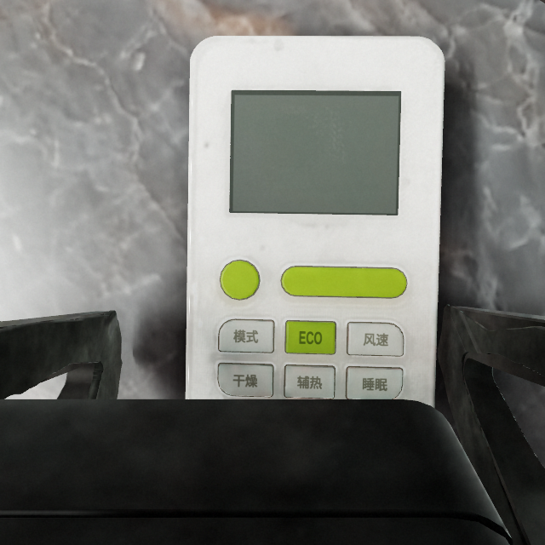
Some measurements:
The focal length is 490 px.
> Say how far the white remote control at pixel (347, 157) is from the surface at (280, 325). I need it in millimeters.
39
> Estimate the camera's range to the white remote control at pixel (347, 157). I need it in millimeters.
104
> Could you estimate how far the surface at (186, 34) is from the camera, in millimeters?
123
